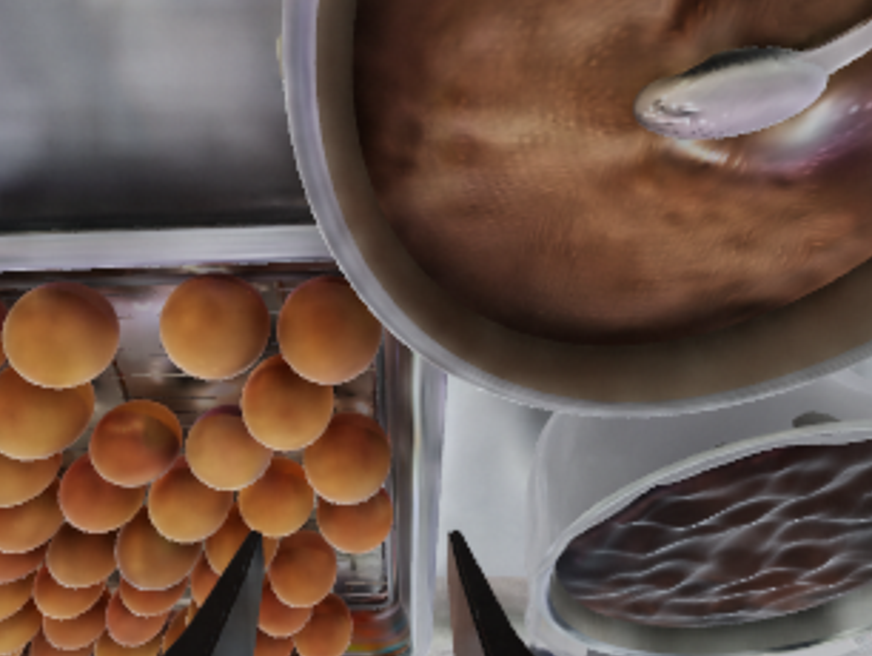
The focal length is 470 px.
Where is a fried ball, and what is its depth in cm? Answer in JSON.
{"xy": [146, 452], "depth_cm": 19.2}
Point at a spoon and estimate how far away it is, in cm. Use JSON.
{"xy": [742, 104], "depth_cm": 10.4}
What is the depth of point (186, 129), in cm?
16.9
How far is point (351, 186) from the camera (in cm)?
11.4
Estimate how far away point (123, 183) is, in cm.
18.0
